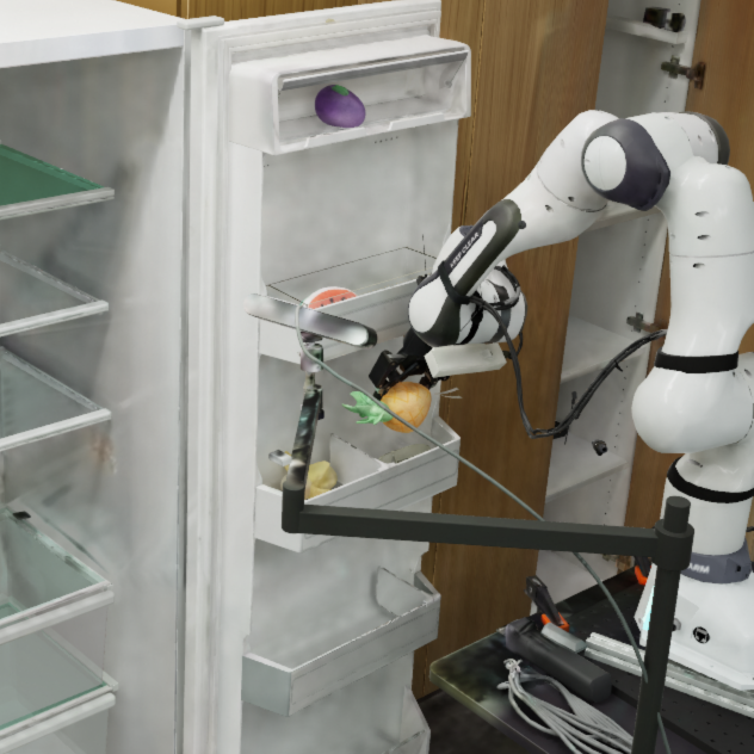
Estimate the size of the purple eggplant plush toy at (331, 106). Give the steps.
Physical size: about 7.7 cm
Endpoints: (314, 106), (363, 106)
Size in pixels = 363 - 314 = 49 px
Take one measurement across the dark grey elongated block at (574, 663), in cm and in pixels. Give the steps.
Physical size: about 16.2 cm
Endpoints: (510, 622), (611, 687)
Size in pixels = sqrt((611 - 510)^2 + (687 - 622)^2) = 120 px
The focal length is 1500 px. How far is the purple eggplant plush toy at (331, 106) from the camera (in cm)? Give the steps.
Distance from the camera = focal length * physical size / size in pixels = 1500 * 7.7 / 49 = 235.7 cm
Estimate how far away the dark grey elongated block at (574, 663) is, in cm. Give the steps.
Distance from the camera = focal length * physical size / size in pixels = 1500 * 16.2 / 120 = 202.5 cm
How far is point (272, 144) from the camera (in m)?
2.239
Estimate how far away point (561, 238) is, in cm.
206.2
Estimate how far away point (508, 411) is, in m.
3.315
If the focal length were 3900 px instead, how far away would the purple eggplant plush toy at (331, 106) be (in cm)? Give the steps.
Distance from the camera = focal length * physical size / size in pixels = 3900 * 7.7 / 49 = 612.9 cm
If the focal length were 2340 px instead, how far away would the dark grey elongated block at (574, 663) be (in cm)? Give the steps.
Distance from the camera = focal length * physical size / size in pixels = 2340 * 16.2 / 120 = 315.9 cm
